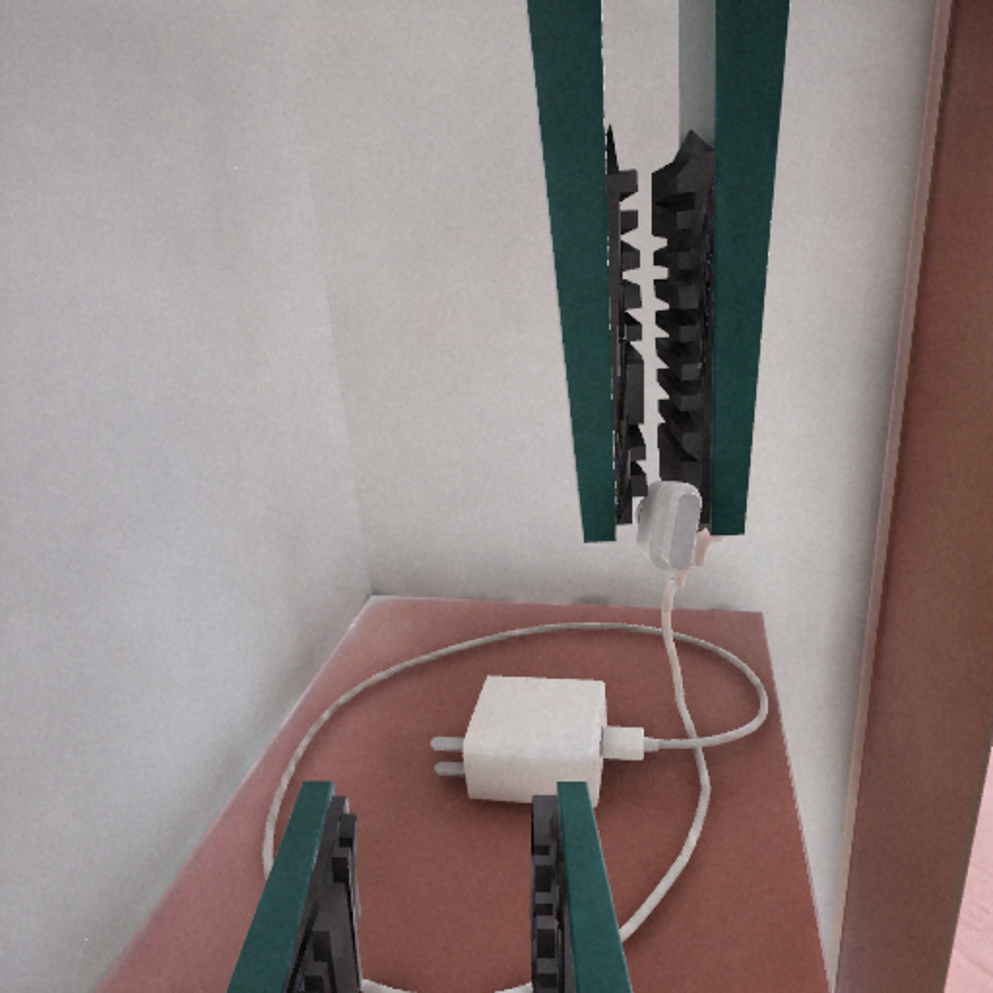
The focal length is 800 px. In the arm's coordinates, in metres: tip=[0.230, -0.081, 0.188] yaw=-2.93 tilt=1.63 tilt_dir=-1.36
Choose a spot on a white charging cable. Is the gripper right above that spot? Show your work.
White charging cable: pixel (640, 914)
Where the gripper would land: below the image
Error right in the image ≈ 0.043 m
Error up in the image ≈ 0.106 m
Image right, in the arm's axes = (cos(yaw), sin(yaw)) = (cos(-2.93), sin(-2.93)) = (-0.978, -0.210)
Image up, in the arm's axes = (-sin(yaw), cos(yaw)) = (0.210, -0.978)
Move = error right × image right + error up × image up = 0.043 × (-0.978, -0.210) + 0.106 × (0.210, -0.978) = (-0.020, -0.113) m
Target = tip + move = (0.230, -0.081) + (-0.020, -0.113) = (0.210, -0.194) m
Length of the move = √((-0.020)² + (-0.113)²) = 0.115 m
Lined up (within 0.02 m)? 0.115 ≥ 0.02, so no
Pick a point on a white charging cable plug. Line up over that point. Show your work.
White charging cable plug: pixel (635, 749)
Where the gripper would land: below the image
Error right in the image ≈ 0.052 m
Error up in the image ≈ 0.171 m
Image right, in the arm's axes = (cos(yaw), sin(yaw)) = (cos(-2.93), sin(-2.93)) = (-0.978, -0.210)
Image up, in the arm's axes = (-sin(yaw), cos(yaw)) = (0.210, -0.978)
Move = error right × image right + error up × image up = 0.052 × (-0.978, -0.210) + 0.171 × (0.210, -0.978) = (-0.015, -0.178) m
Target = tip + move = (0.230, -0.081) + (-0.015, -0.178) = (0.215, -0.259) m
Length of the move = √((-0.015)² + (-0.178)²) = 0.179 m
Lined up before the move (within 0.02 m)? 0.179 ≥ 0.02, so no
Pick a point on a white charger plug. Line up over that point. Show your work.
White charger plug: pixel (534, 714)
Where the gripper would land: below the image
Error right in the image ≈ 0.012 m
Error up in the image ≈ 0.181 m
Image right, in the arm's axes = (cos(yaw), sin(yaw)) = (cos(-2.93), sin(-2.93)) = (-0.978, -0.210)
Image up, in the arm's axes = (-sin(yaw), cos(yaw)) = (0.210, -0.978)
Move = error right × image right + error up × image up = 0.012 × (-0.978, -0.210) + 0.181 × (0.210, -0.978) = (0.026, -0.180) m
Target = tip + move = (0.230, -0.081) + (0.026, -0.180) = (0.256, -0.261) m
Length of the move = √(0.026² + (-0.180)²) = 0.182 m
Lined up before the move (within 0.02 m)? 0.182 ≥ 0.02, so no
